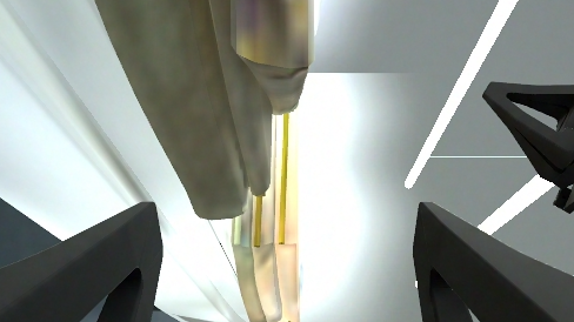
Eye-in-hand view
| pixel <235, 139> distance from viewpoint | 16 inches |
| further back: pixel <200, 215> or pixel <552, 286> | pixel <200, 215> |
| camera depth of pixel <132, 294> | 4 inches |
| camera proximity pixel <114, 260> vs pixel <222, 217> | pixel <114, 260> |
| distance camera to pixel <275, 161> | 30 inches |
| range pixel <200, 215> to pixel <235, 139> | 5 inches |
